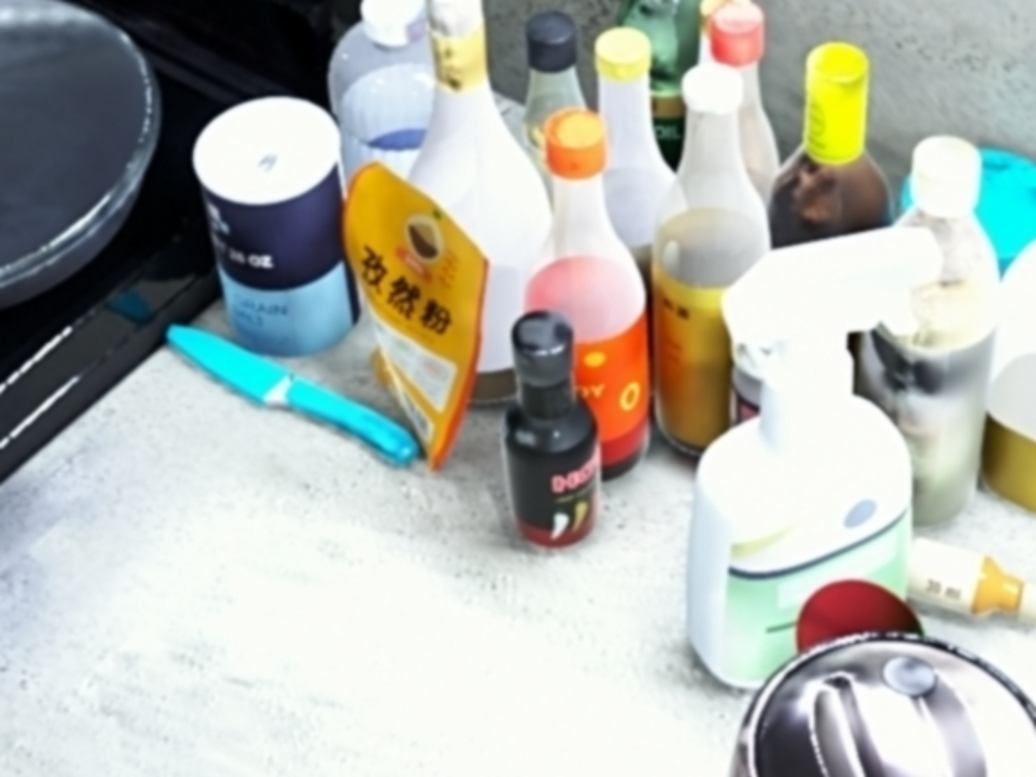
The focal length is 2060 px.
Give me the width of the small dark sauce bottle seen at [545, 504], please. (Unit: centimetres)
5.2 centimetres
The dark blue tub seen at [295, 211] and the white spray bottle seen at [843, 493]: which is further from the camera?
The dark blue tub
